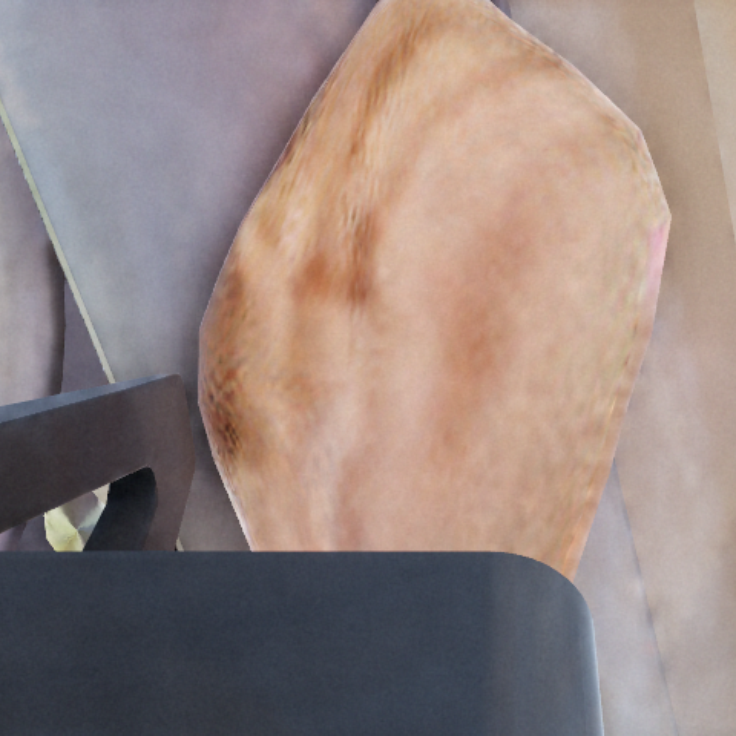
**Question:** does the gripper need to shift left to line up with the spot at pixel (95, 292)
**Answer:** yes

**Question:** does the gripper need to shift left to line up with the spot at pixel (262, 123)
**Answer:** yes

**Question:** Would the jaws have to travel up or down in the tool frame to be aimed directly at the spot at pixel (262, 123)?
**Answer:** up

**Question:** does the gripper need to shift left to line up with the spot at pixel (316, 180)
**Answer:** yes

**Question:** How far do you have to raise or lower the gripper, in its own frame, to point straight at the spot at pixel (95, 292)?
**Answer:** 0.8cm up

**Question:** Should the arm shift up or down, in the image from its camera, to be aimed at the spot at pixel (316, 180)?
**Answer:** up

